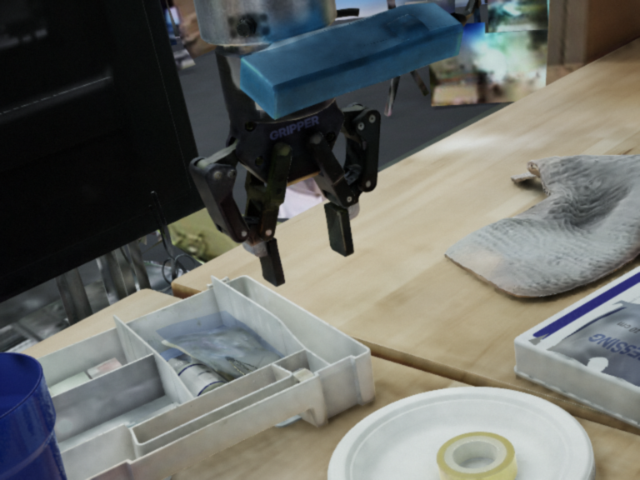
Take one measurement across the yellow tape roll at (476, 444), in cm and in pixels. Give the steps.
Actual size ≈ 4.6 cm
Edge pixels: (436, 455), (515, 455)
Size in the image = 515 - 436 = 79 px
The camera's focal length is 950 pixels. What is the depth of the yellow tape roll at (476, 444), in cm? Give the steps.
Distance from the camera = focal length * actual size / size in the image = 950 * 4.6 / 79 = 55.3 cm
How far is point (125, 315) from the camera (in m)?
0.899
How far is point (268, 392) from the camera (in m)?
0.645
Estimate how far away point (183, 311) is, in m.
0.805
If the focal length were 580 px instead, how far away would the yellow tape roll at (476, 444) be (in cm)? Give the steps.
Distance from the camera = focal length * actual size / size in the image = 580 * 4.6 / 79 = 33.8 cm
